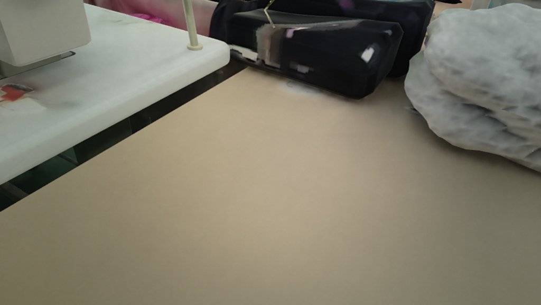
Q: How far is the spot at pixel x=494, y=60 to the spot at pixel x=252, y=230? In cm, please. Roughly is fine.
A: Around 41 centimeters.
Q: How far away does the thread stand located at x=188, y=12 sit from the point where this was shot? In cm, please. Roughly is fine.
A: Around 68 centimeters.
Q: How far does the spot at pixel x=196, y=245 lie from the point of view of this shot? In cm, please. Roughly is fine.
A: Around 41 centimeters.
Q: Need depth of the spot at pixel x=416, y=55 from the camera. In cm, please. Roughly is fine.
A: Around 72 centimeters.
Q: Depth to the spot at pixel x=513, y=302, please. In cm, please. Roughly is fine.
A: Around 38 centimeters.
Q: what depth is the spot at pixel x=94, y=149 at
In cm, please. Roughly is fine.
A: Around 68 centimeters.
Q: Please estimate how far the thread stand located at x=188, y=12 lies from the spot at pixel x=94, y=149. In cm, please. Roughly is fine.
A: Around 31 centimeters.
